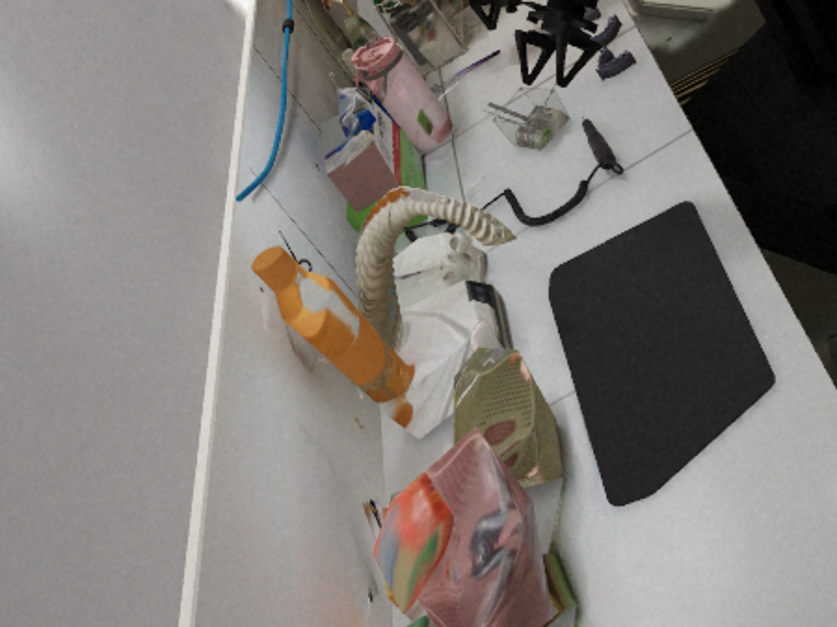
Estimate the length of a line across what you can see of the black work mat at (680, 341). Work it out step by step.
Real size ≈ 25.6 cm
Endpoints: (575, 392), (743, 312)
Size in pixels = √((743 − 575)² + (392 − 312)²) = 186 px
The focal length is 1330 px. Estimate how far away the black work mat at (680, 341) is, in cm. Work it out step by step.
Depth = focal length × real size ÷ size in pixels = 1330 × 25.6 ÷ 186 = 183.1 cm
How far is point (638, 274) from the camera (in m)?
1.95
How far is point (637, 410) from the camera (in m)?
1.75
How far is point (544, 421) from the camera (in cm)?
172.2
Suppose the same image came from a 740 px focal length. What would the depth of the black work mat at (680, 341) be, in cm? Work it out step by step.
Depth = focal length × real size ÷ size in pixels = 740 × 25.6 ÷ 186 = 101.8 cm
